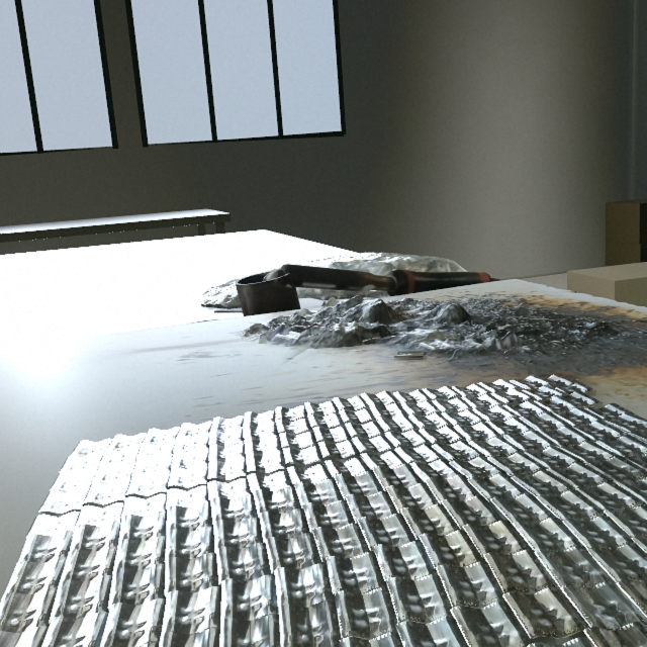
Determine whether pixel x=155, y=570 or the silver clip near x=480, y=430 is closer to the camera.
pixel x=155, y=570
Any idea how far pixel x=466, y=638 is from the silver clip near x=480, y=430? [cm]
13.9
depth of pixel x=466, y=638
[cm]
17.1
